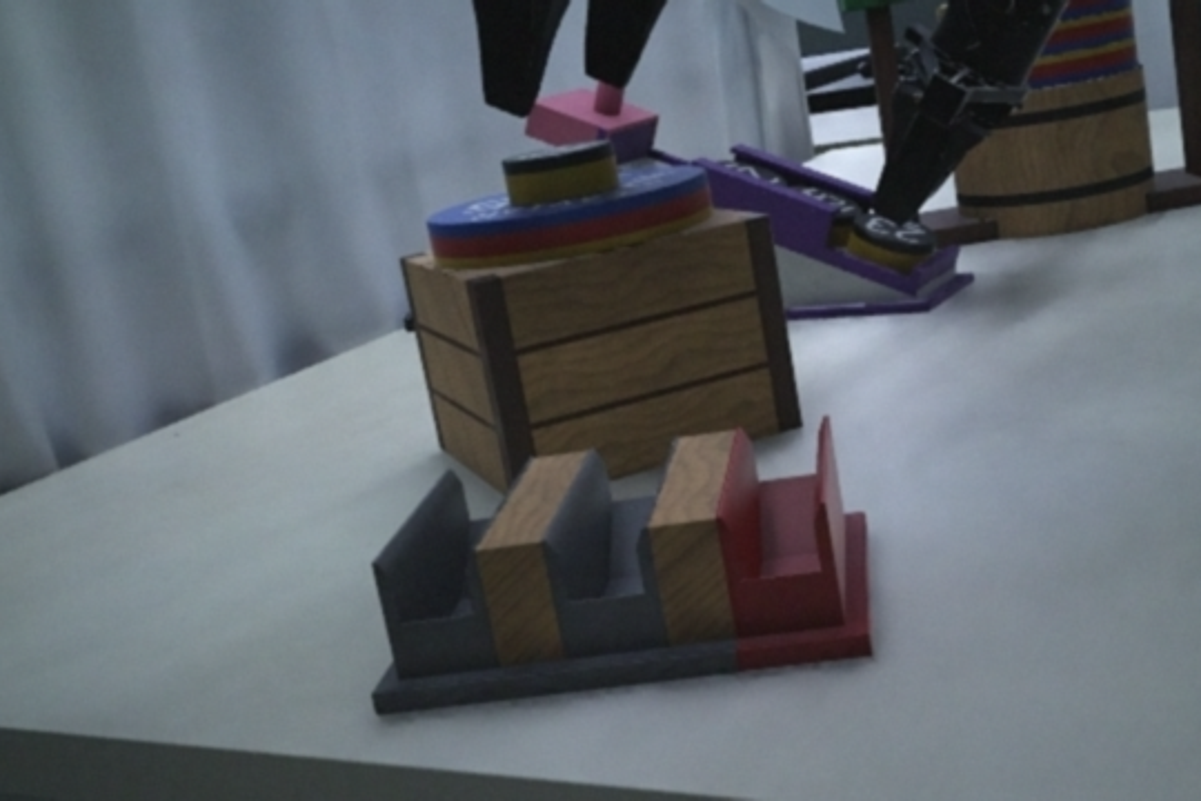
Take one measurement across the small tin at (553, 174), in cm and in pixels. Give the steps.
Physical size ≈ 4.9 cm
Opposite edges: (506, 184), (615, 162)
Size in pixels = √((615 - 506)² + (184 - 162)²) = 111 px
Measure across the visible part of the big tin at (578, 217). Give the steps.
Physical size ≈ 12.3 cm
Opposite edges: (432, 245), (709, 193)
Size in pixels = √((709 - 432)² + (245 - 193)²) = 282 px
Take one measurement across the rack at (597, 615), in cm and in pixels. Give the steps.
Physical size ≈ 16.5 cm
Opposite edges: (378, 592), (866, 534)
Size in pixels = √((866 - 378)² + (592 - 534)²) = 491 px
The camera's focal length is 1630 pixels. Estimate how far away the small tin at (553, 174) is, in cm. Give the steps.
Depth = focal length × physical size / size in pixels = 1630 × 4.9 / 111 = 72.0 cm
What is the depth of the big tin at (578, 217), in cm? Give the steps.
Depth = focal length × physical size / size in pixels = 1630 × 12.3 / 282 = 71.1 cm
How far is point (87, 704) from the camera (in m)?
0.543
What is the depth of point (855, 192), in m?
0.972
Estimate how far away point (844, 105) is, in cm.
234.8
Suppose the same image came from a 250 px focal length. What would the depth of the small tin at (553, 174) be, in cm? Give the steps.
Depth = focal length × physical size / size in pixels = 250 × 4.9 / 111 = 11.0 cm
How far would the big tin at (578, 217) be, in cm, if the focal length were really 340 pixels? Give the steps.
Depth = focal length × physical size / size in pixels = 340 × 12.3 / 282 = 14.8 cm
